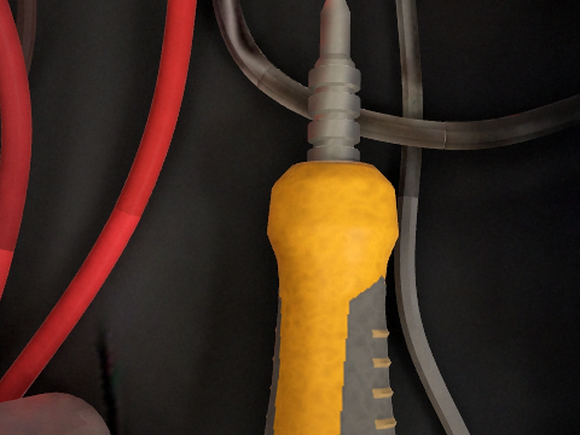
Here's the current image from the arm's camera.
Quick check: how far is the surface at <402, 197> from the thin curved grey rod at <457, 427>? No need to be exact.
=> 3cm or so.
quick q: the thin curved grey rod at <457, 427> under 4cm from the cam? Reply YES or NO.
=> NO.
The brown wire at <375, 126> from the surface at <102, 260>, distance? No need to be exact.
=> Roughly 4cm in a straight line.
Compute the depth of the surface at <299, 236> in camera coordinates. No need to be exact.
=> Depth: 10cm.
distance camera the surface at <413, 262>
No need to be exact.
=> Somewhere near 11cm.
how far away is the surface at <238, 12> from the surface at <413, 262>
No need to be exact.
=> It's about 4cm.
How much distance lies between the surface at <166, 117> and the surface at <331, 248>, point to point? No need to be exact.
=> I'd say 3cm.
Work out how far the brown wire at <375, 126> is from the camera's viewpoint. No need to be exact.
=> Somewhere near 11cm.
